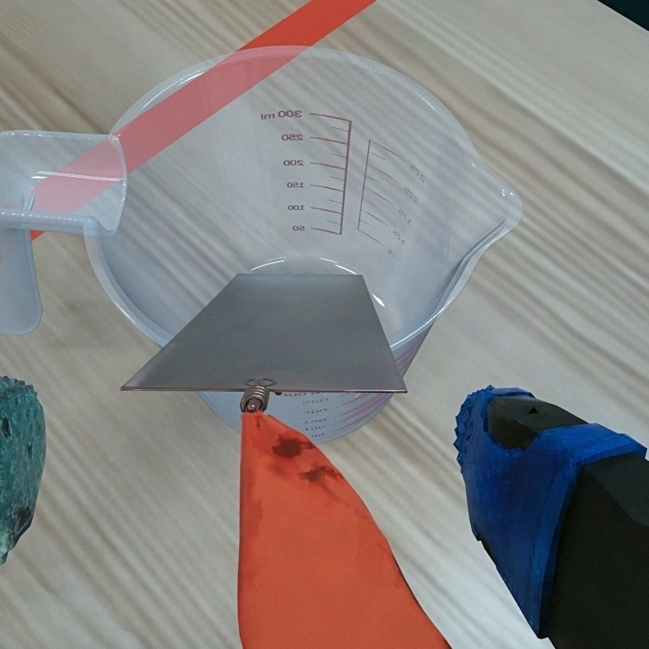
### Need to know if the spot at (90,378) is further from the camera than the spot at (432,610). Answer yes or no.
Yes.

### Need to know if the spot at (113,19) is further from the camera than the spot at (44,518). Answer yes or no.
Yes.

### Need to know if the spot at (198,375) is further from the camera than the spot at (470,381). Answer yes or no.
No.

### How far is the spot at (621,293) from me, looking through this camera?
26.3 cm.

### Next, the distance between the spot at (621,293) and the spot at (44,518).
20.6 cm.

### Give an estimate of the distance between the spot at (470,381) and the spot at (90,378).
12.6 cm.

